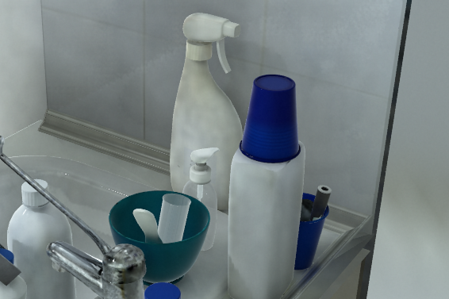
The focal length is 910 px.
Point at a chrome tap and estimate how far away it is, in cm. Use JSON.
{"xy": [117, 260], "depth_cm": 99.7}
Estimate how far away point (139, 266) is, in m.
1.003
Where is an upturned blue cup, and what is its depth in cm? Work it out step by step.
Position in the image: (271, 113)
Opposite edges: (269, 74), (269, 163)
Size in the image = 163 - 74 = 89 px
Actual size ≈ 10.0 cm
Depth = focal length × actual size / size in the image = 910 × 10.0 / 89 = 102.2 cm
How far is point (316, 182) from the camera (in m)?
1.289
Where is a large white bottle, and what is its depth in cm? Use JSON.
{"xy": [251, 182], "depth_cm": 102.9}
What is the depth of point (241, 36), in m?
1.253
